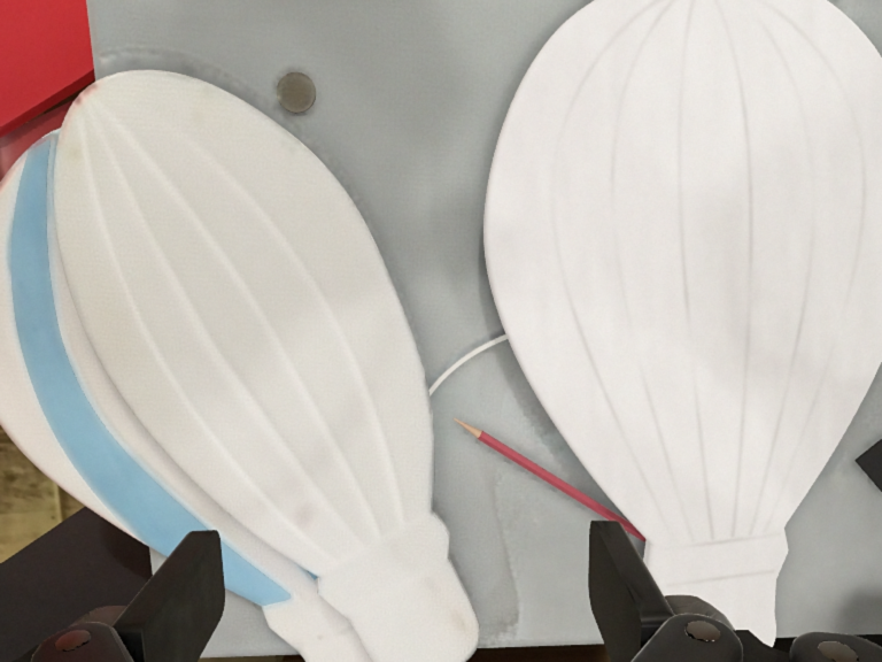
object width the small round disc: 2.2 centimeters.
the white foam balloon at (222, 216) distance to camera: 34.7 centimeters.
camera-to-red pencil distance: 37.5 centimeters.
d(the red pencil at (498, 446), the small round disc at (296, 87)): 23.9 centimeters.
range to the small round disc: 35.6 centimeters.
